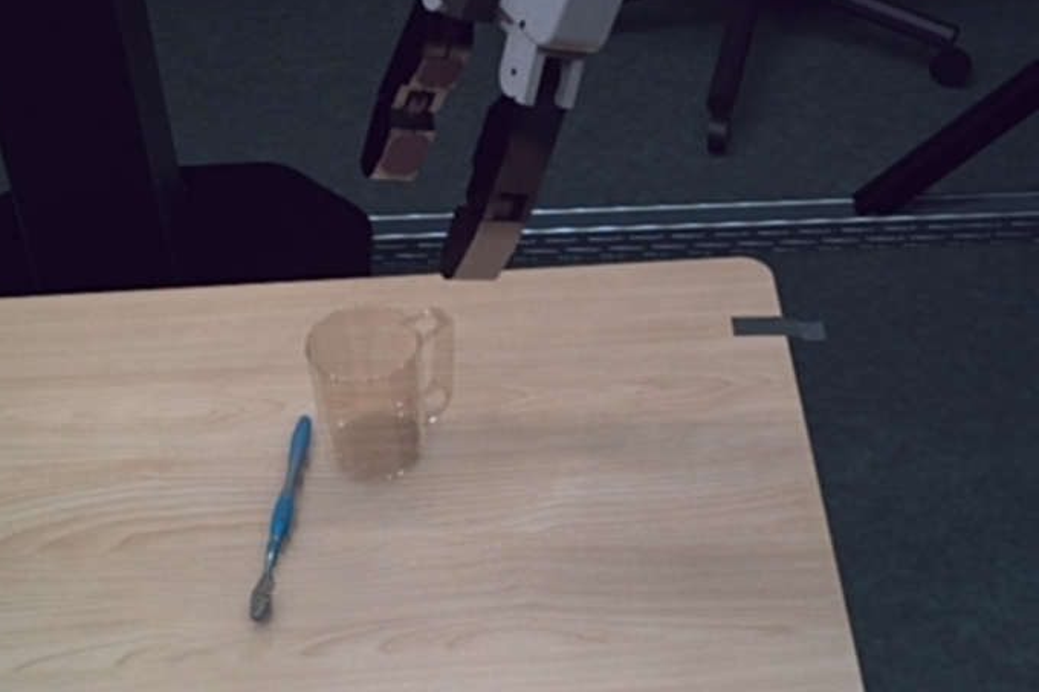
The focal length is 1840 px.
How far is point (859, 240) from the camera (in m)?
2.375
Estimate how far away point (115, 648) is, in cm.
116.6
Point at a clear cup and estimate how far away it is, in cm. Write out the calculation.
Position in the image: (378, 370)
Endpoints: (379, 303), (379, 482)
Size in pixels = 482 - 303 = 179 px
Physical size ≈ 12.2 cm
Distance from the camera = focal length × physical size / size in pixels = 1840 × 12.2 / 179 = 125.4 cm
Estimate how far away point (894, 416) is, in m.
2.152
